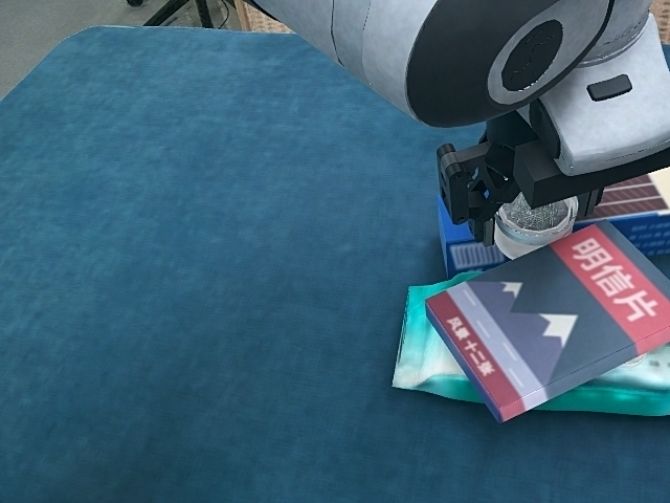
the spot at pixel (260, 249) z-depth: 68.6cm
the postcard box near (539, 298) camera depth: 52.0cm
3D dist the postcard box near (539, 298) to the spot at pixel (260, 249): 26.3cm
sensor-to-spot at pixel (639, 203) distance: 59.6cm
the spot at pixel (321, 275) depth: 65.5cm
